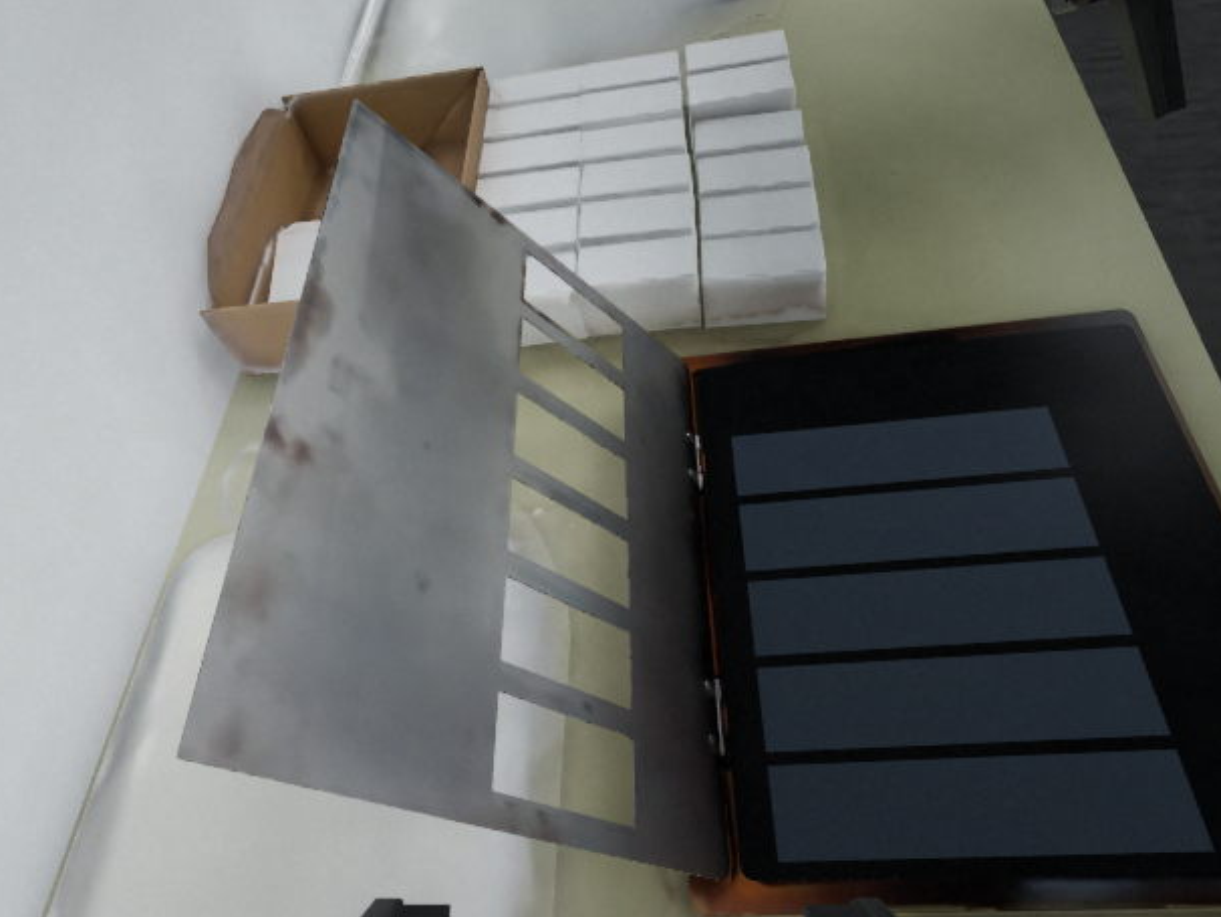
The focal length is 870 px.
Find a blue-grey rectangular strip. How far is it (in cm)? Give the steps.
Position in the image: (988, 617)
Edges: (751, 618), (1118, 595)
Size in the image = √((1118 − 751)² + (618 − 595)²) = 368 px
Actual size ≈ 17.1 cm
Depth = focal length × actual size / size in the image = 870 × 17.1 / 368 = 40.4 cm
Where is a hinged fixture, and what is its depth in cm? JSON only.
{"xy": [393, 583], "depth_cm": 29.7}
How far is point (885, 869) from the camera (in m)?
0.366
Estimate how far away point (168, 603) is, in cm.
51.4
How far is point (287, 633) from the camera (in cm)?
25.9
